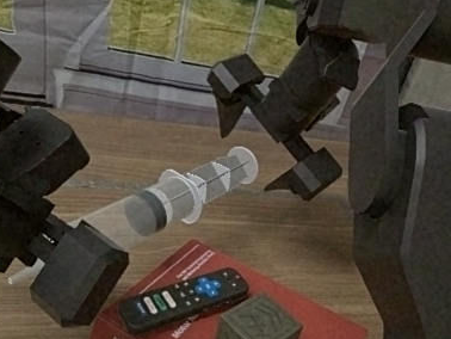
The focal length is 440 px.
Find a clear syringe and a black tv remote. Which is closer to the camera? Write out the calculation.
Clear syringe: at (115, 223), depth: about 40.1 cm
Black tv remote: at (207, 299), depth: about 44.1 cm
Comparison: 40.1 < 44.1
Answer: clear syringe
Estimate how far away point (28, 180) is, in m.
0.293
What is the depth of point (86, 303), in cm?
29.0
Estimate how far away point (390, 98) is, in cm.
16.4
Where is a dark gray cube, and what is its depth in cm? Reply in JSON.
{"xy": [249, 332], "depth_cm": 37.4}
